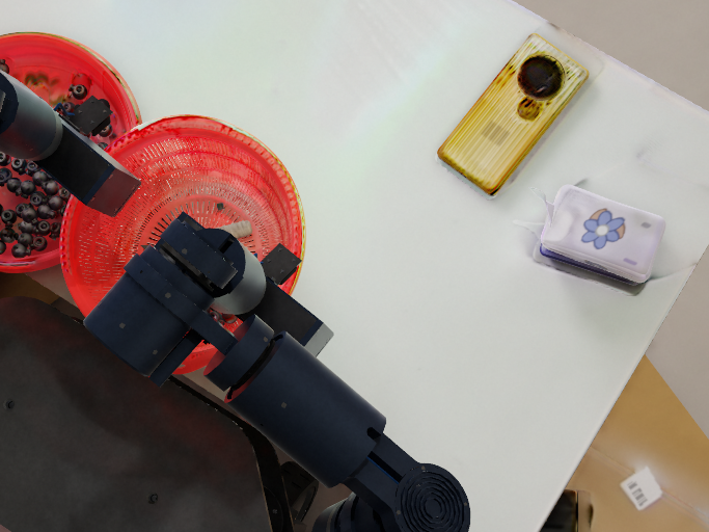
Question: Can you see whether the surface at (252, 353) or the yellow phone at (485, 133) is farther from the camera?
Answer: the yellow phone at (485, 133)

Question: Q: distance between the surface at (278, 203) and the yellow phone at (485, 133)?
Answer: 0.22 m

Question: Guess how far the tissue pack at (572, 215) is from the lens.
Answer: 1.47 m

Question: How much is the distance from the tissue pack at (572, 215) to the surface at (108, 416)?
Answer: 0.56 m

